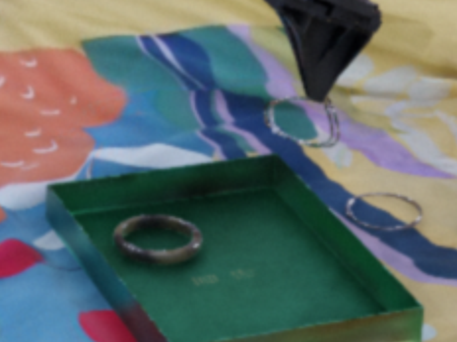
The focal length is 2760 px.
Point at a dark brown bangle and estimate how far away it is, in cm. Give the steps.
Pixel: (121, 248)
Endpoints: (112, 239), (200, 239)
Apparent size = 200 − 112 = 88 px
Real size ≈ 7.5 cm
Distance = focal length × real size ÷ apparent size = 2760 × 7.5 ÷ 88 = 235.2 cm
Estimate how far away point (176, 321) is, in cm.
222.9
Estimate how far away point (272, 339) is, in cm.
216.0
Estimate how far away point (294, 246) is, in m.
2.360
